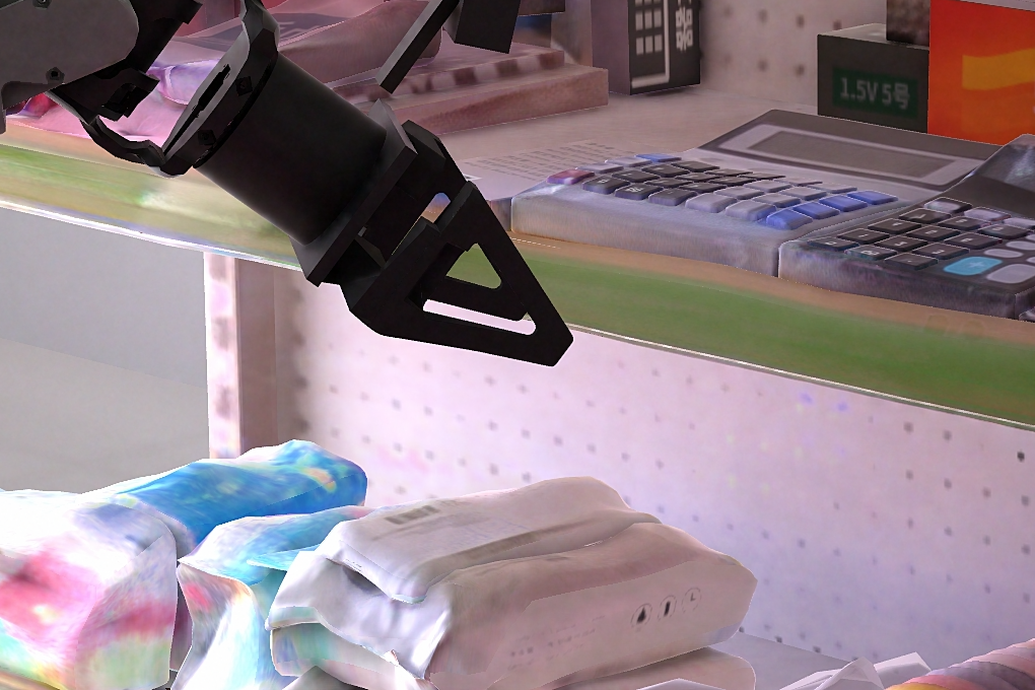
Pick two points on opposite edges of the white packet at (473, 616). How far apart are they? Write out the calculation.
True size ≈ 23.4 cm
Edge pixels: (270, 633), (753, 593)
Size in the image = √((753 − 270)² + (633 − 593)²) = 485 px
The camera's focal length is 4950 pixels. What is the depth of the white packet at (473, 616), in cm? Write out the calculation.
Distance from the camera = focal length × true size / size in the image = 4950 × 23.4 / 485 = 238.8 cm
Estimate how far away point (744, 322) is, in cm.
203.5
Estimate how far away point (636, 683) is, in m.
2.308
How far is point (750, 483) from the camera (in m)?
2.552
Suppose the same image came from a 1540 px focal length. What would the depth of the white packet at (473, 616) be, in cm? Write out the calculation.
Distance from the camera = focal length × true size / size in the image = 1540 × 23.4 / 485 = 74.3 cm
